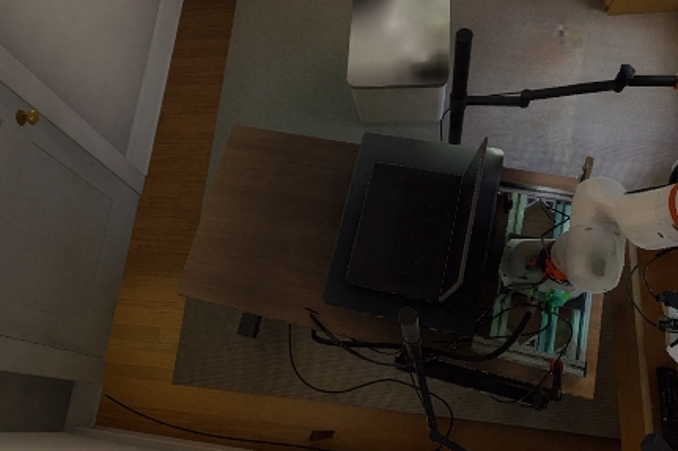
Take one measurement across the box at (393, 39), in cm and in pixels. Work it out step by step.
True size ≈ 41.7 cm
Edge pixels: (349, 39), (449, 39)
Apparent size = 449 - 349 = 100 px
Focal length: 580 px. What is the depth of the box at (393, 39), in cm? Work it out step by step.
Distance = focal length × true size / apparent size = 580 × 41.7 / 100 = 241.9 cm
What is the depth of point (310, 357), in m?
2.37
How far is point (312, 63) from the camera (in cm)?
290.1
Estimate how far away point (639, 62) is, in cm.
253.3
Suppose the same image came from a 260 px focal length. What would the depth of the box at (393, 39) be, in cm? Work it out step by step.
Distance = focal length × true size / apparent size = 260 × 41.7 / 100 = 108.4 cm
